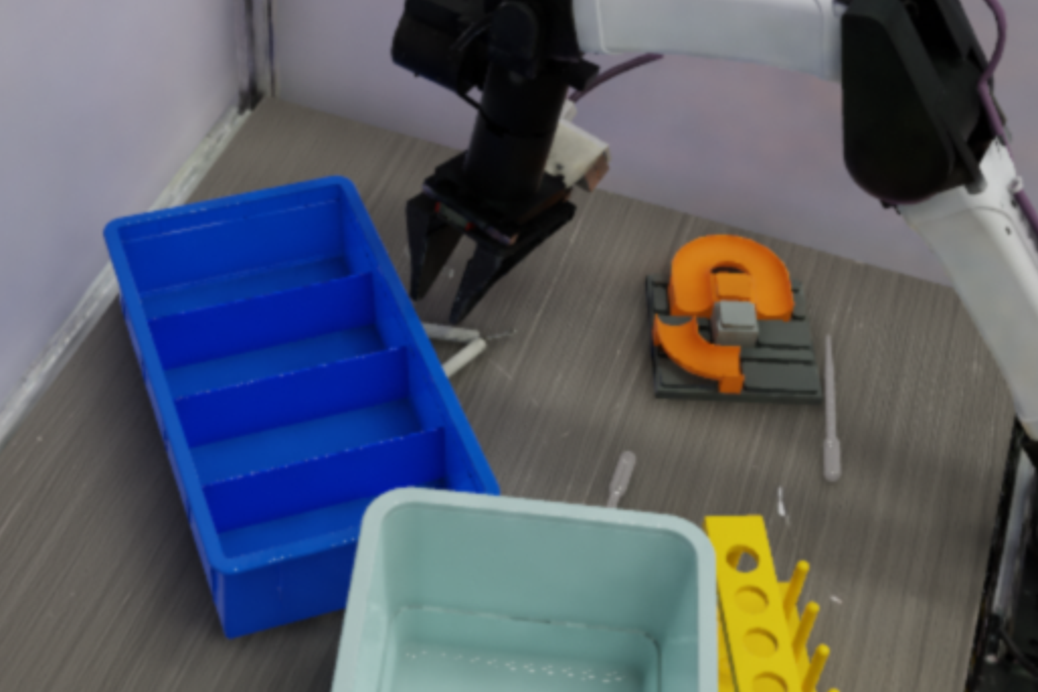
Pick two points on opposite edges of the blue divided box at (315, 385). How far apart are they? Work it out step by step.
Real span: about 20.1 cm
Opposite edges: (161, 435), (432, 349)
Span in the image = sqrt((432 - 161)^2 + (435 - 349)^2) = 284 px
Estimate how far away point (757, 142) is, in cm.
135.0
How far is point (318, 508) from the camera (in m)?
1.131
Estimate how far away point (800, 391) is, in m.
1.220
